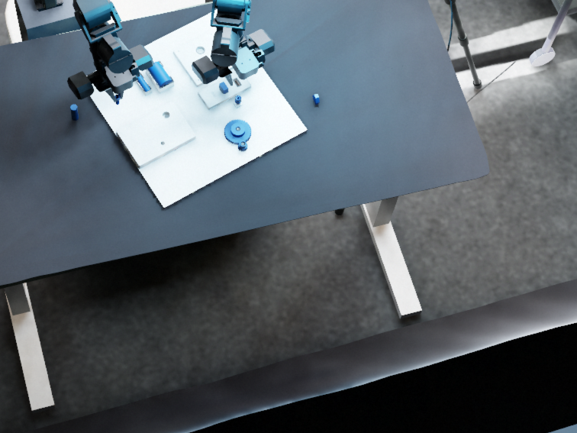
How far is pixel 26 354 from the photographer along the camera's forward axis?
3.706 m

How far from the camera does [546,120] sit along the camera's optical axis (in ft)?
13.678

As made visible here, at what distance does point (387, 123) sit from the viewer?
3140 mm

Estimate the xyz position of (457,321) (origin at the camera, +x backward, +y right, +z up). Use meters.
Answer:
(-3.812, 0.474, -0.293)

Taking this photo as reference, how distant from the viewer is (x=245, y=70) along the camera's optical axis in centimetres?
295.8

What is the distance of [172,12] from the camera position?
322.2 cm

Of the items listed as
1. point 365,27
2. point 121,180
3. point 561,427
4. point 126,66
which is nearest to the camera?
point 126,66

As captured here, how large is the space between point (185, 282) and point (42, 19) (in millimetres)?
980

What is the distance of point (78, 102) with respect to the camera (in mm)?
3103

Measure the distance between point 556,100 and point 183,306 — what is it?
4.381 feet

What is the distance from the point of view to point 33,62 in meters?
3.138

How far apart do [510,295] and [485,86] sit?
27.07 inches

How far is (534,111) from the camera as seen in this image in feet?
13.712

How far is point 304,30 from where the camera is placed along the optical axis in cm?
322.8

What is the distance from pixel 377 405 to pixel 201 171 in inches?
40.98

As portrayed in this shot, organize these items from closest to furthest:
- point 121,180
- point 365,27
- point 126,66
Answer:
point 126,66, point 121,180, point 365,27

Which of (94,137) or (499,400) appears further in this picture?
(499,400)

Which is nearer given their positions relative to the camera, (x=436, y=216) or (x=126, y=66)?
(x=126, y=66)

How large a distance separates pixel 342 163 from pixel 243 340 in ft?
2.918

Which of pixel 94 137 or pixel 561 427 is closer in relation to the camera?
pixel 94 137

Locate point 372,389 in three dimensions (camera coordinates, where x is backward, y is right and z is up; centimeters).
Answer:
(-377.0, 23.4, -48.2)

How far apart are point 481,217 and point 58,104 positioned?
4.775 feet

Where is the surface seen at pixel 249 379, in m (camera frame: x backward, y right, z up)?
(-3.698, -0.105, -0.444)
